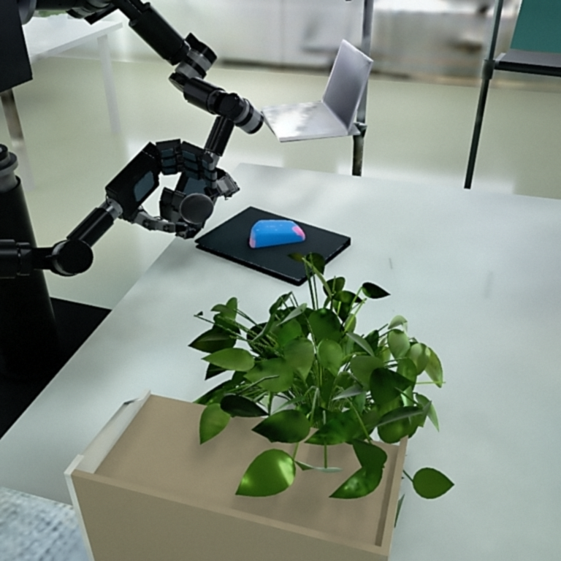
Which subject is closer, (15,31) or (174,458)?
(174,458)

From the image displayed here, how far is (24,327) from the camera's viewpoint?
5.290ft

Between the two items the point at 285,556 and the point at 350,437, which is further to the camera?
the point at 350,437

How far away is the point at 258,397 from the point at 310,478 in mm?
110

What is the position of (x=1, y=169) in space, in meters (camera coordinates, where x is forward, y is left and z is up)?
(1.410, 0.631, 0.252)

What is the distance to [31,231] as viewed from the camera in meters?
1.544

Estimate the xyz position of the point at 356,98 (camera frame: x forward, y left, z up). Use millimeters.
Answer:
(1933, -237, 563)

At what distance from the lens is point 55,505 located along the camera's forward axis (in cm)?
86.7

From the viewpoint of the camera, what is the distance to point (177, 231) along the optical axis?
1389 mm

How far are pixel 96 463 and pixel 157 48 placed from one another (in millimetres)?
1263

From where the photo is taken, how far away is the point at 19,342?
64.24 inches

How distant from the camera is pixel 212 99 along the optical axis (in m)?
1.622

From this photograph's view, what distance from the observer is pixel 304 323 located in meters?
0.882

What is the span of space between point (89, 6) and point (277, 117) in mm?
747

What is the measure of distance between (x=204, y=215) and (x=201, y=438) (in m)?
0.800

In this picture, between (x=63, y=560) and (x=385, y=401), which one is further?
(x=63, y=560)

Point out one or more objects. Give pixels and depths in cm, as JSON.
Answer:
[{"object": "blue tissue pack", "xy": [285, 228], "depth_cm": 157.9}, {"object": "laptop", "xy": [300, 121], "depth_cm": 208.1}, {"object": "potted plant", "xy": [345, 420], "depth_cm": 66.5}]

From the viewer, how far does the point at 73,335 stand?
1.855 m
